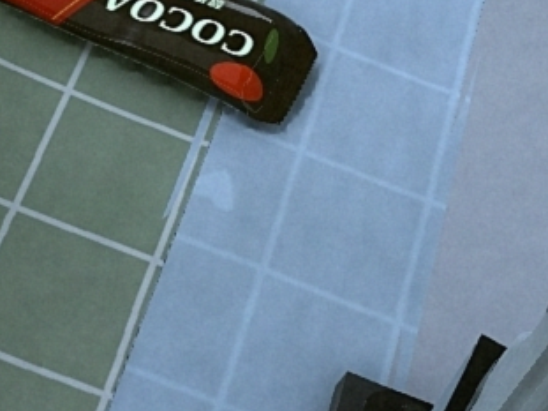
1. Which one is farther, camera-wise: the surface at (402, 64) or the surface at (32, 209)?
the surface at (402, 64)
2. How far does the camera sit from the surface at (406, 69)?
523 millimeters
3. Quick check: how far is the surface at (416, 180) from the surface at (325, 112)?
40 millimeters
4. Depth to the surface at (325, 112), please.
502 millimeters
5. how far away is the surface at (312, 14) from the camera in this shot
523 millimeters
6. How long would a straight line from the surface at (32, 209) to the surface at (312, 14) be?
137 millimeters
